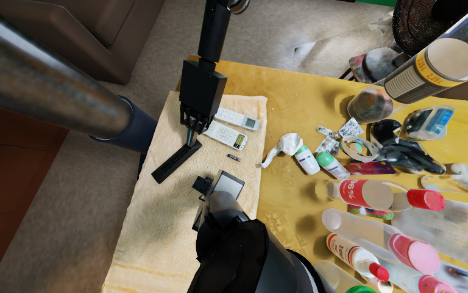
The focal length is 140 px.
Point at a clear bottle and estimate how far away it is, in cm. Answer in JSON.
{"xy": [388, 195], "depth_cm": 25.0}
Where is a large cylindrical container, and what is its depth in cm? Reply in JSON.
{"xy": [431, 71], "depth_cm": 27.2}
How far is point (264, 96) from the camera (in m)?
0.506
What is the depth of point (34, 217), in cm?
118.1
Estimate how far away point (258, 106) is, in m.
0.493
